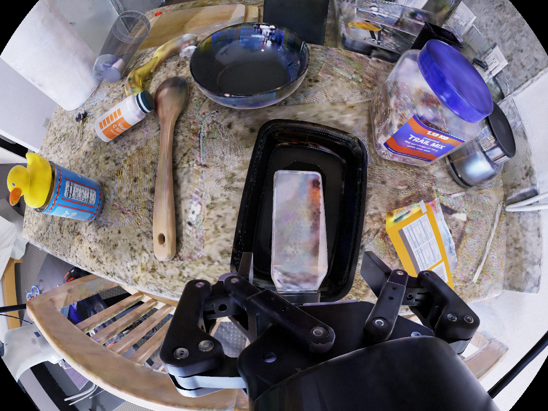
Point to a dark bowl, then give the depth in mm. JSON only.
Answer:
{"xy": [235, 80], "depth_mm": 320}

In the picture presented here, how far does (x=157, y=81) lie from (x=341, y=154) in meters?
0.366

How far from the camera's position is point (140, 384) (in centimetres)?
18.8

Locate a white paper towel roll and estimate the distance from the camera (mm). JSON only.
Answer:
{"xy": [75, 81], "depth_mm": 262}

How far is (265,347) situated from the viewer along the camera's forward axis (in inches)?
2.68

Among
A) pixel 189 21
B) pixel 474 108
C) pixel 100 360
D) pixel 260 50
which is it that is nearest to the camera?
pixel 474 108

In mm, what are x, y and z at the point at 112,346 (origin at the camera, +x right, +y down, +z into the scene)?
(-285, 248, 244)

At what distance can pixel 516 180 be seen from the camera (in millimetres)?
264

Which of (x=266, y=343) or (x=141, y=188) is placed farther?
(x=141, y=188)

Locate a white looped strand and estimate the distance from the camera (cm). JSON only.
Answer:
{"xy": [513, 208], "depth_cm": 26.7}

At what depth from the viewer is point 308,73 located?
33.1cm

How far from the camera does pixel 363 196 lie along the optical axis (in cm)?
24.9

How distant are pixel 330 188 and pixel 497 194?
0.441 m

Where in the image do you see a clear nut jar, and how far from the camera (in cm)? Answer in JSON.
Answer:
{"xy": [403, 139], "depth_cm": 23.4}

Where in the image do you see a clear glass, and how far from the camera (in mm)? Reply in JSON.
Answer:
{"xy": [130, 23], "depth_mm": 268}

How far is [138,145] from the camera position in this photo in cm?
30.2

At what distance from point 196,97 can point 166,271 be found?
0.283 meters

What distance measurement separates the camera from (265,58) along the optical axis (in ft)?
1.067

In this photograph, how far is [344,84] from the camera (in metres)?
0.329

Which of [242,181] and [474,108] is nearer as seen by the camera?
[474,108]

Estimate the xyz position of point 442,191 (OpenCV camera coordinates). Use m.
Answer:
(0.299, -0.025, 0.300)

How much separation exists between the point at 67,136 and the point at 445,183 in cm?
78.5
